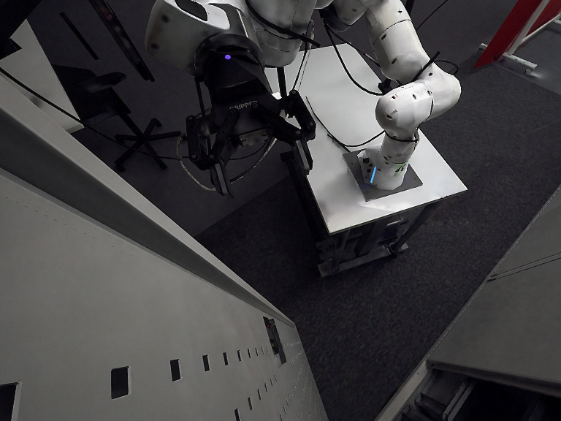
Query: Given 100 centimeters, is the office chair at pixel x=90, y=85 nearer the camera than that?
Result: no
Query: Depth of the surface at x=183, y=45 from the viewer? Give it in cm. Answer in a sentence.
Result: The scene depth at the surface at x=183, y=45 is 27.4 centimeters.
Query: Between the surface at x=18, y=222 and the surface at x=426, y=395, which is at greater depth? Answer in a sentence.
Result: Of the surface at x=18, y=222 and the surface at x=426, y=395, the camera is farther from the surface at x=426, y=395.
Query: need distance the office chair at pixel x=90, y=85 to the surface at x=183, y=45
Give it in cm. Answer in a sentence.
Result: The office chair at pixel x=90, y=85 and the surface at x=183, y=45 are 168.7 centimeters apart.
Query: For the surface at x=380, y=241 and the surface at x=50, y=294, whose distance to the camera is larger? Answer in a sentence.
Result: Seen from the camera, of the surface at x=380, y=241 and the surface at x=50, y=294 the further one is the surface at x=380, y=241.
Query: Which one is more distant from the lens: the surface at x=453, y=202 or the surface at x=99, y=385? Answer in a sentence.
Result: Between the surface at x=453, y=202 and the surface at x=99, y=385, the one lying at greater depth is the surface at x=453, y=202.
